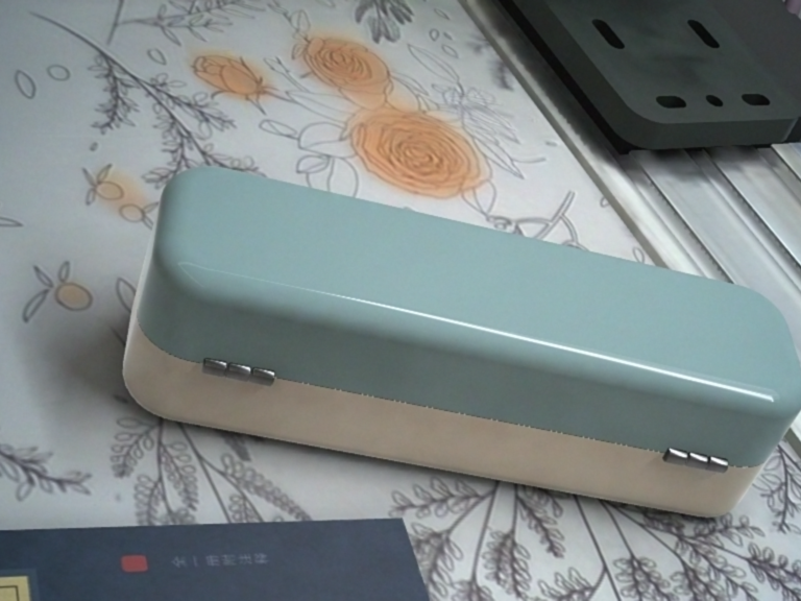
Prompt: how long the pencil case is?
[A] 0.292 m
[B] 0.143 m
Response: B

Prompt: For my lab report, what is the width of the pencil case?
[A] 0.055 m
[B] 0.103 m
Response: A

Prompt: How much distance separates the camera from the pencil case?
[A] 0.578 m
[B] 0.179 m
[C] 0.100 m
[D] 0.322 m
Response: D

